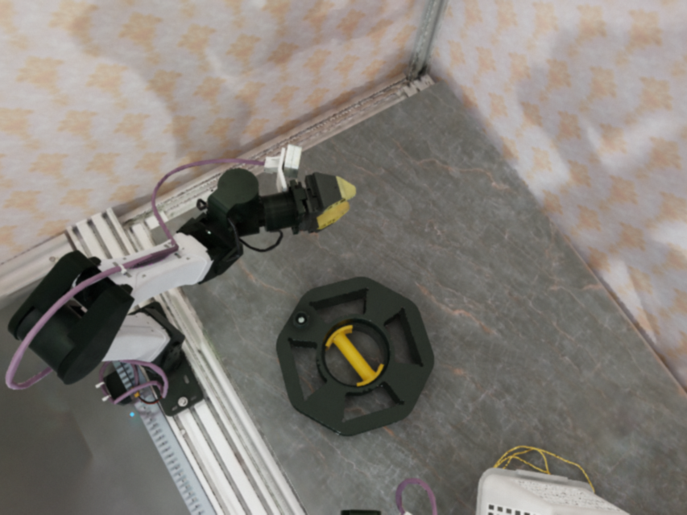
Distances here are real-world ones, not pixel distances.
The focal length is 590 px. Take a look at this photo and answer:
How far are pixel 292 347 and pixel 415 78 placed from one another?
651mm

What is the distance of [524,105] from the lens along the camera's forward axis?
1.09m

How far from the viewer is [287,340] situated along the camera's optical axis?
1013 millimetres

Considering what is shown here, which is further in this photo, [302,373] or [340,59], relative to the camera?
[340,59]

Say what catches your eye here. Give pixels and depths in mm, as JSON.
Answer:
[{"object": "black cable reel", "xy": [395, 378], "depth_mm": 1000}]

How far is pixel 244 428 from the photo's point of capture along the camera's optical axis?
41.10 inches

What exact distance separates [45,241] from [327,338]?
0.57m

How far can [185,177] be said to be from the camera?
1.22m

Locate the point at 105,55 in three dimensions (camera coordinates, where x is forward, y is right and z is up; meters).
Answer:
(0.825, -0.329, 0.279)

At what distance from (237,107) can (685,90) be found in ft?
2.41

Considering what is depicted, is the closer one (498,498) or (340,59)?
(498,498)

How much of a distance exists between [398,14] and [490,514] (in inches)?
36.80

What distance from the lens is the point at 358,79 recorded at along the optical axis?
1.27 m

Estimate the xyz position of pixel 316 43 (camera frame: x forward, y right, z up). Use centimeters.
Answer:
(106.5, -4.9, 38.7)

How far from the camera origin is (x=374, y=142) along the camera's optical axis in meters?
1.23

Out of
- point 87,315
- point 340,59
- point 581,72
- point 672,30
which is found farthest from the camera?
point 340,59

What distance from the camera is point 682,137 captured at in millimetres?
817

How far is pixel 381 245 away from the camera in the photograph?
3.792 ft
